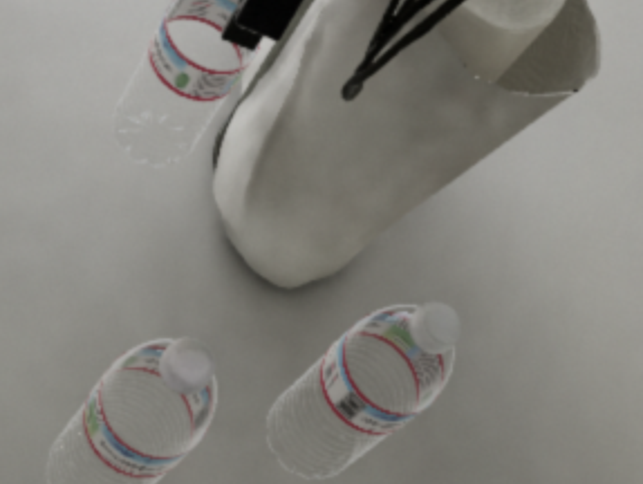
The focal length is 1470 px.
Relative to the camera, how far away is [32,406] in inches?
36.40

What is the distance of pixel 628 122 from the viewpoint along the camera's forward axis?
1.25 meters

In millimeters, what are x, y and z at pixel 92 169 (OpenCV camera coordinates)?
(-159, -51, 1019)

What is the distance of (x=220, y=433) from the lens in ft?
3.18

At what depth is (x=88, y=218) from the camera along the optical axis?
39.38 inches

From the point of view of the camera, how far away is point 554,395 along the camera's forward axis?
1.09m

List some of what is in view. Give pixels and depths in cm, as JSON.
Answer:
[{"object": "water bottle", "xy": [334, 391], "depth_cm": 88.5}]

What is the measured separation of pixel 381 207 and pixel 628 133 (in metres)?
0.37

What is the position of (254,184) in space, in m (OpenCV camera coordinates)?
(-0.045, -0.038, 0.990)

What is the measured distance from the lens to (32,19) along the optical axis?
1.05 meters

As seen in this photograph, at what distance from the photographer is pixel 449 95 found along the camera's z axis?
83.6 centimetres

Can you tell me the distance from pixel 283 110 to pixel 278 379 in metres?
0.19

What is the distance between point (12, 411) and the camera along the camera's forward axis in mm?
918
